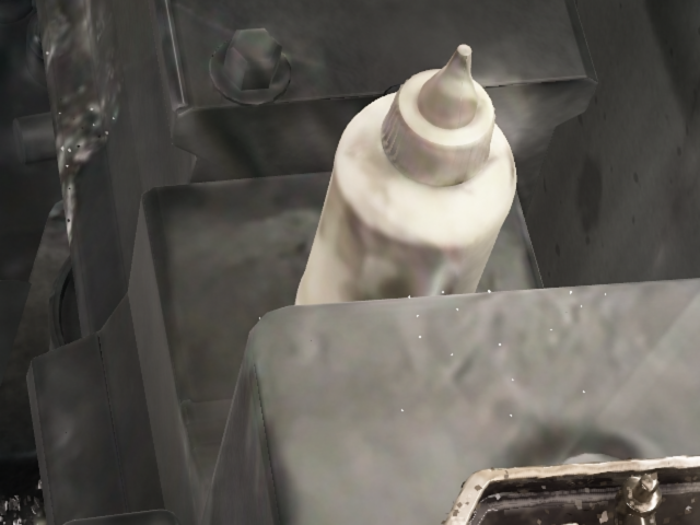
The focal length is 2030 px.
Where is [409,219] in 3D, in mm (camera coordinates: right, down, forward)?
(18, -13, 597)

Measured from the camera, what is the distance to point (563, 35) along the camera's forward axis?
0.714 m

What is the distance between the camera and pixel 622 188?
1.300m

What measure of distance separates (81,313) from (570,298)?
0.340 metres

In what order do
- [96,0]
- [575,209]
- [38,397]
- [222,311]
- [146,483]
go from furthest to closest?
[575,209] > [96,0] > [38,397] > [146,483] > [222,311]

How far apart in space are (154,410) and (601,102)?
0.657 metres

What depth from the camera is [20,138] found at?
1.647m

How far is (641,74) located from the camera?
1253 mm

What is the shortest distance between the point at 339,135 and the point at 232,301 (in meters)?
0.070

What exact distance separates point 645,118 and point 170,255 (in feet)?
2.014

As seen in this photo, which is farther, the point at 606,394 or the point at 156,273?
the point at 156,273

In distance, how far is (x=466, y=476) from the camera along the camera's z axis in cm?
50.9

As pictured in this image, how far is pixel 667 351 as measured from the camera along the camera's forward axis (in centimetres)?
53.7

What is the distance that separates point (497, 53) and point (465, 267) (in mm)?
114

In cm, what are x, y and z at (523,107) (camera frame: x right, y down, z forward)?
(6.1, -5.4, 71.4)

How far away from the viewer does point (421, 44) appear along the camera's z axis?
702 millimetres

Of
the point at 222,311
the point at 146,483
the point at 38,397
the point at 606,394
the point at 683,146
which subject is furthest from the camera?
the point at 683,146

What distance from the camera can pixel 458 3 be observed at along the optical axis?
71.3 centimetres

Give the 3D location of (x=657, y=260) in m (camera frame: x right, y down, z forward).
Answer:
(0.191, -0.001, 1.256)

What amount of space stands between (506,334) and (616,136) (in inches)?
31.04

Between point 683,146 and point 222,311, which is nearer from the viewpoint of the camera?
point 222,311

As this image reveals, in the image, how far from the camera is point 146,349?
73.7 cm

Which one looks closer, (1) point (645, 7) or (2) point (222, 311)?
(2) point (222, 311)
